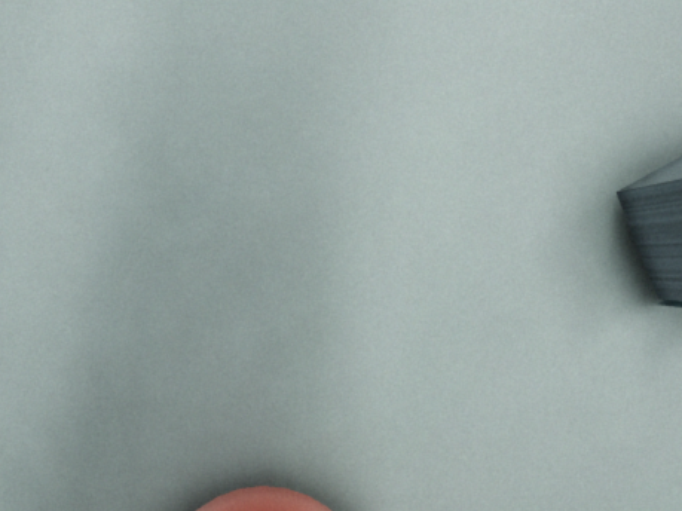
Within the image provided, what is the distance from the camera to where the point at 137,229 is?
12.9 centimetres

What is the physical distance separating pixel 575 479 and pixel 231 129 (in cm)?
6.4

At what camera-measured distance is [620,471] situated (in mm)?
133

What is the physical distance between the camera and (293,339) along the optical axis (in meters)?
0.13

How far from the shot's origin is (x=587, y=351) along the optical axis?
133 mm

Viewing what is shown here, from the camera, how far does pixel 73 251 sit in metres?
0.13

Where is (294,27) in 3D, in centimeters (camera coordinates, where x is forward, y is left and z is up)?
(13.0, 0.6, 2.9)

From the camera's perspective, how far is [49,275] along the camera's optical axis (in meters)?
0.13

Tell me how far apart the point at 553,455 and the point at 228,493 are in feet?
0.14

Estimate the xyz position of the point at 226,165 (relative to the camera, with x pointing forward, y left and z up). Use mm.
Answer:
(130, 15, 12)

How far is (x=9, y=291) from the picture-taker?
12.7 cm

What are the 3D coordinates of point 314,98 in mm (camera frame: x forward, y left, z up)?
(131, 4, 20)

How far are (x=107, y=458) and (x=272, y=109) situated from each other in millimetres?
50

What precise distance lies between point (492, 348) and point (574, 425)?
15 mm

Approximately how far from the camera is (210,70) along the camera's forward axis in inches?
5.10

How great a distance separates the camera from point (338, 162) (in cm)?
13.1
